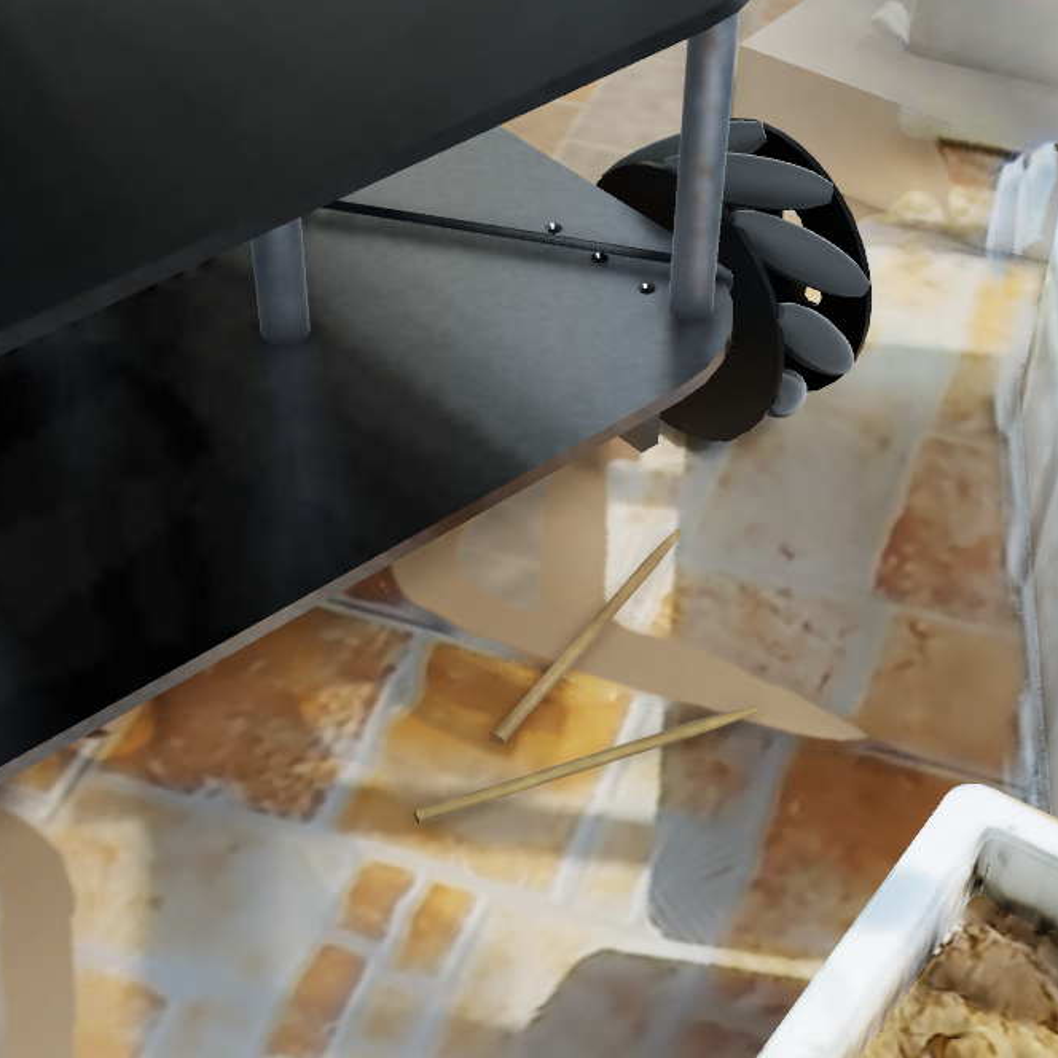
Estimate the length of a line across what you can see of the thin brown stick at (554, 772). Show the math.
Actual span ≈ 16.7 cm
Endpoints: (415, 817), (756, 708)
Span in pixels = √((756 − 415)² + (817 − 708)²) = 358 px
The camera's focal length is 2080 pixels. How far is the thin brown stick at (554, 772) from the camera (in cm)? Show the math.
Depth = focal length × actual span ÷ span in pixels = 2080 × 16.7 ÷ 358 = 97.0 cm
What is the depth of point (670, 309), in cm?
93.2
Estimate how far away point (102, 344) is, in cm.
91.7
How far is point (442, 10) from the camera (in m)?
0.767
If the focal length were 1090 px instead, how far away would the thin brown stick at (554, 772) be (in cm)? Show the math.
Depth = focal length × actual span ÷ span in pixels = 1090 × 16.7 ÷ 358 = 50.8 cm
